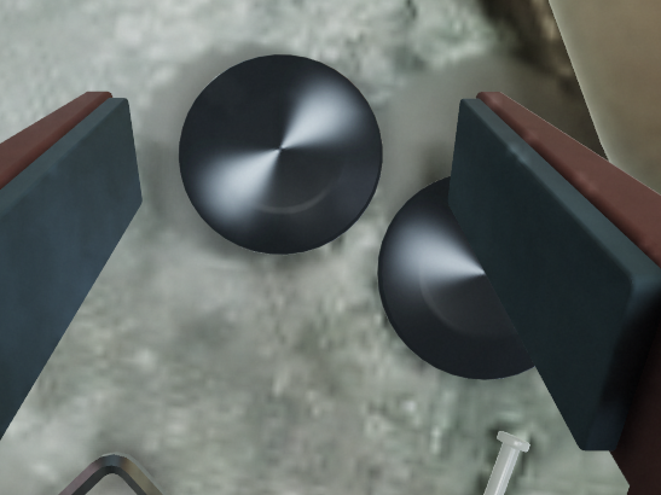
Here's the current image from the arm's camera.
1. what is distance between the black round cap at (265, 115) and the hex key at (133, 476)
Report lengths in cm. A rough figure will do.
Roughly 8 centimeters.
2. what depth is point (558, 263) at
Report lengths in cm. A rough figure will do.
Roughly 6 centimeters.
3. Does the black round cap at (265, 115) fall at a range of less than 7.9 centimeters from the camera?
No.
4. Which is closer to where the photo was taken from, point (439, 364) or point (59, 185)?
Point (59, 185).
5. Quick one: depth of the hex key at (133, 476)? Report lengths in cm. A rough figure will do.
Roughly 12 centimeters.
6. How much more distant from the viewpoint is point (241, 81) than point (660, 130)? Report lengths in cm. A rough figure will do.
Roughly 4 centimeters.
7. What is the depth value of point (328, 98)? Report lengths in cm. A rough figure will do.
Roughly 13 centimeters.
